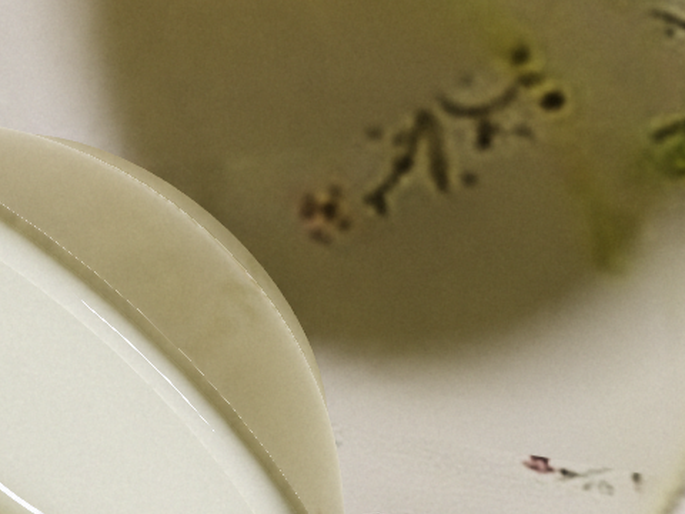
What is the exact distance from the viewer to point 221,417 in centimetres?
7.3

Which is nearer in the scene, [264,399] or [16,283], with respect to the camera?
[264,399]

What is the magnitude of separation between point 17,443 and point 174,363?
0.084m

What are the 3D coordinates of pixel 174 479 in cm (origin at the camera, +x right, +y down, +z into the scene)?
(-2.4, 3.1, 13.5)

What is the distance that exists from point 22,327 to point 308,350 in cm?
4.2

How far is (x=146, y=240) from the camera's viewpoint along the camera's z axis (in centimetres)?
9.1

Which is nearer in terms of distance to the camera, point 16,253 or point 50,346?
point 16,253

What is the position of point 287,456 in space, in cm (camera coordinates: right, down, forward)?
(-0.5, 1.8, 8.7)

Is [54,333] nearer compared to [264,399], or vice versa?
[264,399]

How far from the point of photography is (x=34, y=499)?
150 millimetres

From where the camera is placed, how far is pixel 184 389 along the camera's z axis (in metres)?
0.072

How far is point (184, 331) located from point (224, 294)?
1.2 cm

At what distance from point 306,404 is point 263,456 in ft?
0.082

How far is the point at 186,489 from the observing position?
0.135 m

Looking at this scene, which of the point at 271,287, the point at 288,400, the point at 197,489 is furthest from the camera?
the point at 197,489

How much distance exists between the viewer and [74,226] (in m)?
0.084

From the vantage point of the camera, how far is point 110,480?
0.141 meters

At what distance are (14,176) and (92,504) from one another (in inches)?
2.93

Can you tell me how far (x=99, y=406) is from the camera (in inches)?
5.25

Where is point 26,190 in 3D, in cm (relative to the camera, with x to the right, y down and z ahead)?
(-2.8, -0.6, 8.5)

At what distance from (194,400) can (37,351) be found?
68 mm

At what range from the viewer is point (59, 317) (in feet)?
0.417

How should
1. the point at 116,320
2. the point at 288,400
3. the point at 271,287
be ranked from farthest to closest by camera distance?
the point at 271,287 → the point at 288,400 → the point at 116,320
